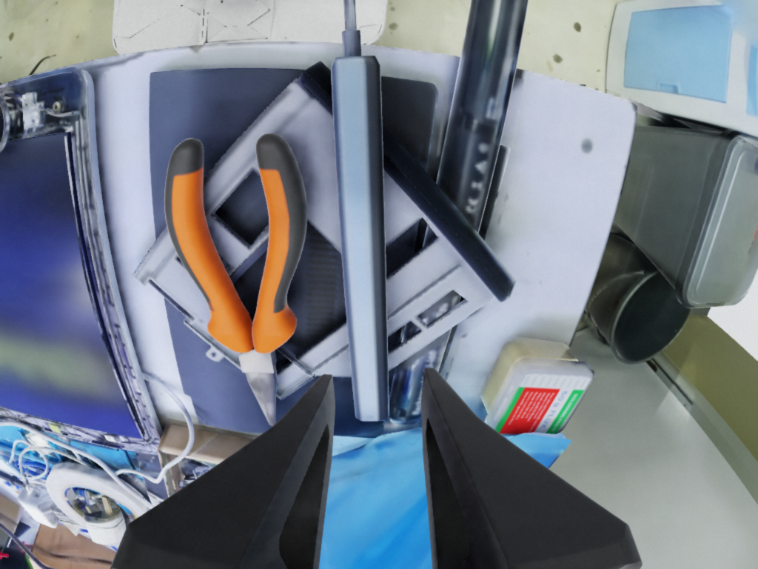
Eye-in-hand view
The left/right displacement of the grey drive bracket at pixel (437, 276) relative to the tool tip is 1.0 inches right.
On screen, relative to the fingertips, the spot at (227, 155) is higher.
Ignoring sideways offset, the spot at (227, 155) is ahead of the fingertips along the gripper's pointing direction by 2.8 inches.
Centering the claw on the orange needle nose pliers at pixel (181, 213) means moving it 3.1 inches left and 1.5 inches up.
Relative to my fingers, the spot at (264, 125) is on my left.
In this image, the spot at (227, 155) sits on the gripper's left.
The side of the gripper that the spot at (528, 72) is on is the right.
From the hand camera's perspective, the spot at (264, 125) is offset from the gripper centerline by 2.7 inches up.
